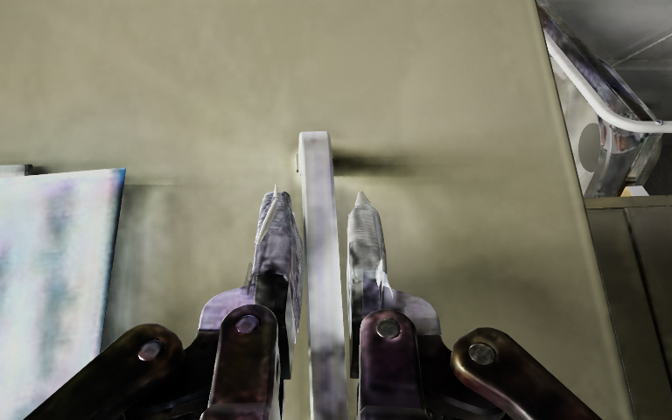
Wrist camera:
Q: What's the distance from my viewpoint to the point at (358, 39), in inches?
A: 8 in
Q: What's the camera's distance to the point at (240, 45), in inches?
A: 8 in
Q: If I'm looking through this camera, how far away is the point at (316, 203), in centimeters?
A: 14 cm
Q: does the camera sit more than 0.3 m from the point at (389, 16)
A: no
